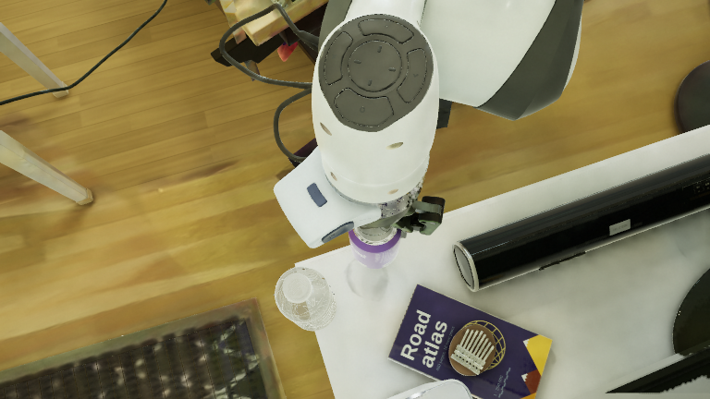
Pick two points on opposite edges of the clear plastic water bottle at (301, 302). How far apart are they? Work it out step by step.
Physical size ≈ 6.1 cm
Opposite edges: (287, 317), (326, 278)
Size in the image = √((326 - 287)² + (317 - 278)²) = 55 px
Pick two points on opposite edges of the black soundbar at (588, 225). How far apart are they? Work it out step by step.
Physical size ≈ 7.0 cm
Opposite edges: (579, 198), (597, 248)
Size in the image = √((597 - 579)² + (248 - 198)²) = 53 px
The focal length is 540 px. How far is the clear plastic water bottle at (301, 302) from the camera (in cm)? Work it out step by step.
Distance from the camera = focal length · physical size / size in the image = 540 · 6.1 / 55 = 59.9 cm
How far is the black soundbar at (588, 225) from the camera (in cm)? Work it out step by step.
Distance from the camera = focal length · physical size / size in the image = 540 · 7.0 / 53 = 71.3 cm
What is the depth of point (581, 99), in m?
1.569
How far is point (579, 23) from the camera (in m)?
0.358
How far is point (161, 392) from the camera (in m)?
1.368
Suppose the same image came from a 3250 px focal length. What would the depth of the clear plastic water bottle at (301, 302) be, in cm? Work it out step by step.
Distance from the camera = focal length · physical size / size in the image = 3250 · 6.1 / 55 = 360.5 cm
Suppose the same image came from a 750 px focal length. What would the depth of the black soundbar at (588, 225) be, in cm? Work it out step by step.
Distance from the camera = focal length · physical size / size in the image = 750 · 7.0 / 53 = 99.1 cm
